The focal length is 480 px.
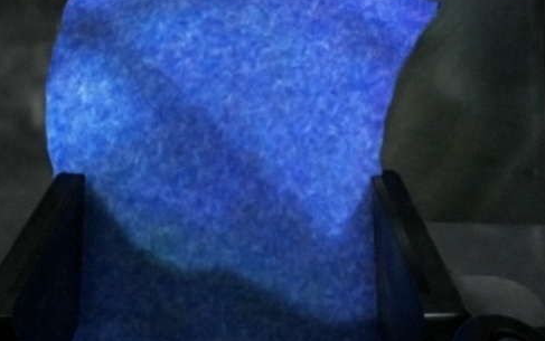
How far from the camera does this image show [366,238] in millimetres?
90

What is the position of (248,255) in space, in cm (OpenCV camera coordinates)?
(-0.4, 1.5, 8.7)

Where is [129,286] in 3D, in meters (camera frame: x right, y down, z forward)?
(-0.026, 0.021, 0.087)

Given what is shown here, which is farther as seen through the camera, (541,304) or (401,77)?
(401,77)

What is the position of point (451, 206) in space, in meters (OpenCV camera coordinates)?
(0.170, 0.034, 0.466)

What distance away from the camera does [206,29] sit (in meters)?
0.091

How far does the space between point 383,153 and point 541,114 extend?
26.7 cm

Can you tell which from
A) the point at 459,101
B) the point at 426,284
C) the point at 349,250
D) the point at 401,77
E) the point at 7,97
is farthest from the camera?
the point at 401,77

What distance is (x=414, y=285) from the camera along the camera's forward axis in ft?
0.225

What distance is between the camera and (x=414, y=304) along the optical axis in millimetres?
69

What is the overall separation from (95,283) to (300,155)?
1.75 inches

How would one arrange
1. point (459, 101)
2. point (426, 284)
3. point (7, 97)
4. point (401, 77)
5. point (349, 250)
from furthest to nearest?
1. point (401, 77)
2. point (459, 101)
3. point (7, 97)
4. point (349, 250)
5. point (426, 284)

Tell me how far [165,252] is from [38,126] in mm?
187

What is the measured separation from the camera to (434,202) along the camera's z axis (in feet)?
1.634

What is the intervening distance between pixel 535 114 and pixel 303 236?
1.156ft

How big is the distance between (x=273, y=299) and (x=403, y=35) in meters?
0.056

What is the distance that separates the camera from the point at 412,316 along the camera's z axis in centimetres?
7.0

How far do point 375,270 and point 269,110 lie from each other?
35 mm

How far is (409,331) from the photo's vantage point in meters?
0.071

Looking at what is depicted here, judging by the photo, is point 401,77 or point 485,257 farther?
point 401,77

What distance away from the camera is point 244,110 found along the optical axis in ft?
0.294

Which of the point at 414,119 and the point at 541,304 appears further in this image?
the point at 414,119

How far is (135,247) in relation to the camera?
0.286 ft
